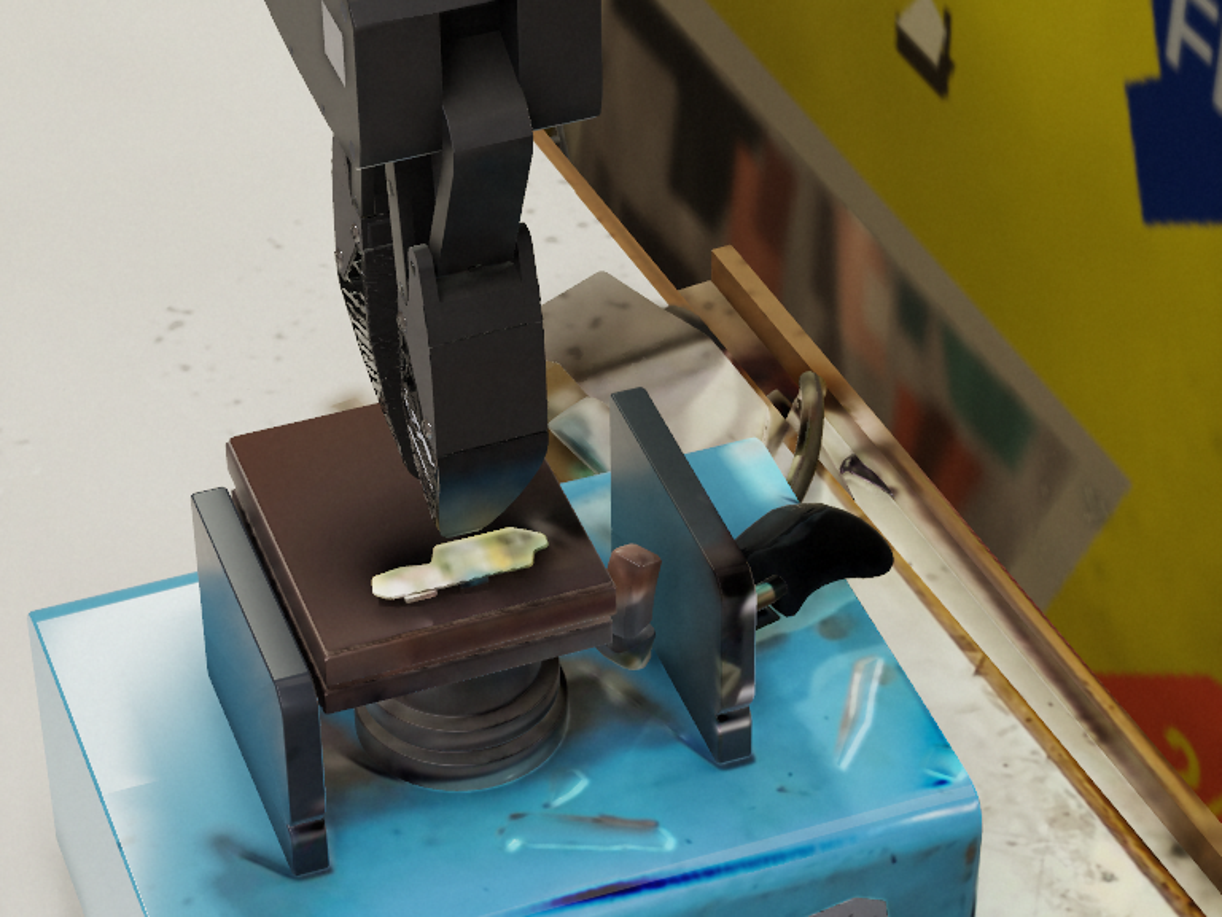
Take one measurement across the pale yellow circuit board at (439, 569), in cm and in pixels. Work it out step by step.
Physical size ≈ 4.4 cm
Endpoints: (372, 587), (547, 542)
Size in the image = sqrt((547 - 372)^2 + (587 - 542)^2) = 181 px
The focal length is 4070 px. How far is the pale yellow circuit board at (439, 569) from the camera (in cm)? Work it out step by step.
Distance from the camera = focal length * physical size / size in the image = 4070 * 4.4 / 181 = 98.9 cm
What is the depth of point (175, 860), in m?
1.01
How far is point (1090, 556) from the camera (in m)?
1.86
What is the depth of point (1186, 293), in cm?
171.6
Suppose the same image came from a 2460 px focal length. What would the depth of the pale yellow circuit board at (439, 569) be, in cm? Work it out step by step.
Distance from the camera = focal length * physical size / size in the image = 2460 * 4.4 / 181 = 59.8 cm
